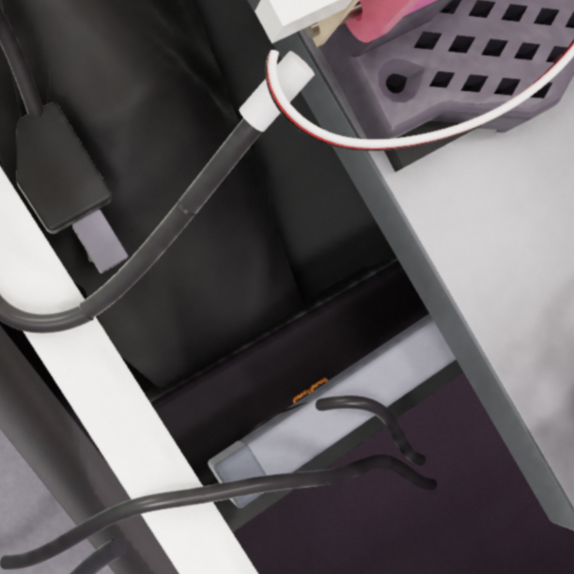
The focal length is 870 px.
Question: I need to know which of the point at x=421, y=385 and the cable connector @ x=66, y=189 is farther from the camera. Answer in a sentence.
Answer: Of the point at x=421, y=385 and the cable connector @ x=66, y=189, the one with the larger depth is the point at x=421, y=385.

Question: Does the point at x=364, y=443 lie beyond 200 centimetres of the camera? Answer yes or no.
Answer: No.

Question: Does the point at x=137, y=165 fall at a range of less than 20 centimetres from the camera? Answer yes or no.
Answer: No.

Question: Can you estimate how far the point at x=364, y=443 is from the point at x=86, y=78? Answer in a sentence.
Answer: The point at x=86, y=78 and the point at x=364, y=443 are 79.3 centimetres apart.

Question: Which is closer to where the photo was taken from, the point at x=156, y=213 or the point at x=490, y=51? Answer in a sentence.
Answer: In the depth comparison of the point at x=156, y=213 and the point at x=490, y=51, the closer one is the point at x=490, y=51.

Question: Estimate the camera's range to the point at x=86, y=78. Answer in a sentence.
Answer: The point at x=86, y=78 appears at a camera distance of 25.4 centimetres.

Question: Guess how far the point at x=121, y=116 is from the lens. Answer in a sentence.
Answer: The camera is separated from the point at x=121, y=116 by 25.3 centimetres.

